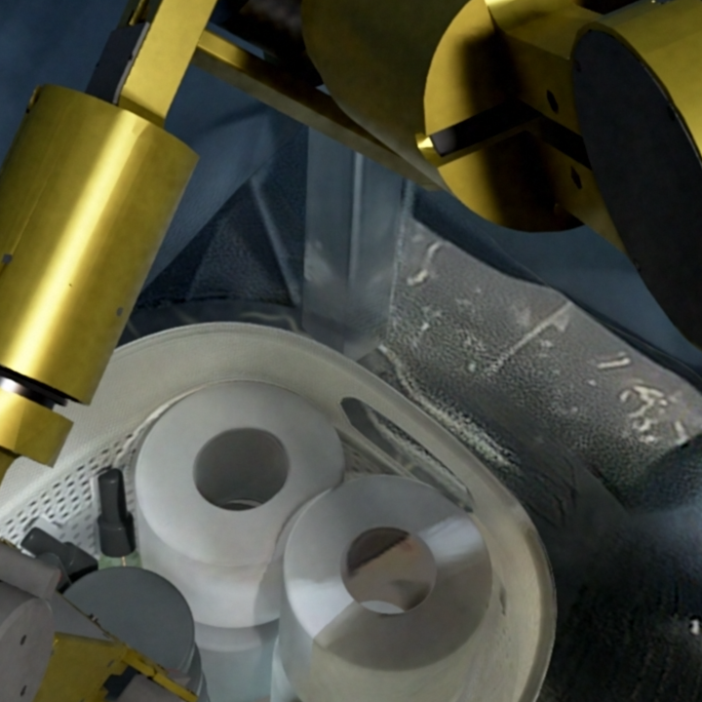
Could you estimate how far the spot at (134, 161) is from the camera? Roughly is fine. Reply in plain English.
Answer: Looking through the camera, the spot at (134, 161) is about 79cm away.
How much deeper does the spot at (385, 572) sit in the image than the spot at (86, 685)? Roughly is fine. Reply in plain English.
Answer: With the spot at (86, 685) set to zero depth, the spot at (385, 572) sits at 17cm.
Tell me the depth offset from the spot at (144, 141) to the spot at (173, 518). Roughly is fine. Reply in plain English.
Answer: Subtracting the depth of the spot at (144, 141) from that of the spot at (173, 518) gives 36cm.
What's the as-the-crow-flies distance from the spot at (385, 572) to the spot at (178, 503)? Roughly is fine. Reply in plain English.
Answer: The segment joining the spot at (385, 572) and the spot at (178, 503) has a length of 12cm.
